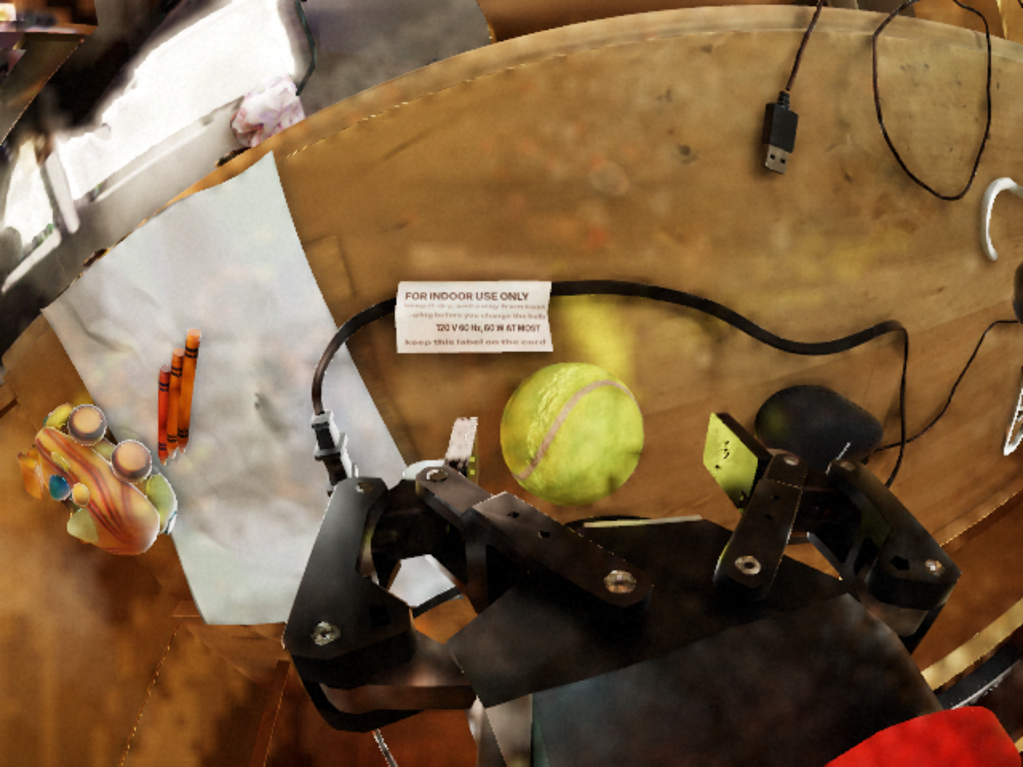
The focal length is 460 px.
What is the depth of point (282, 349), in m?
0.208
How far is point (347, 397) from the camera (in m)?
0.222
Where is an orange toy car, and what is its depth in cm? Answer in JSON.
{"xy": [136, 500], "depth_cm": 21.9}
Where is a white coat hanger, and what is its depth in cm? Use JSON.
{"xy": [985, 211], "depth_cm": 15.9}
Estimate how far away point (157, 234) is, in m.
0.173
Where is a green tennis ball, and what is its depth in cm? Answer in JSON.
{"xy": [593, 417], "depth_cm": 16.8}
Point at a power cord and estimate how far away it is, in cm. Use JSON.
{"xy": [416, 315], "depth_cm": 17.6}
